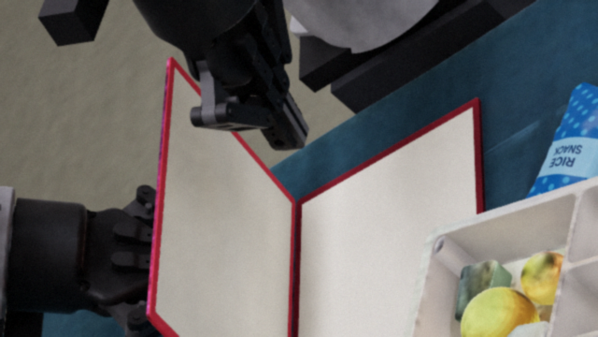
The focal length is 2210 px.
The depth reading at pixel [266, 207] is 4.9 ft.
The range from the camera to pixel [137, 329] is 4.7 ft.
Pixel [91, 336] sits 5.4 ft from the camera.
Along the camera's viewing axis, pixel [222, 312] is 4.5 ft out.
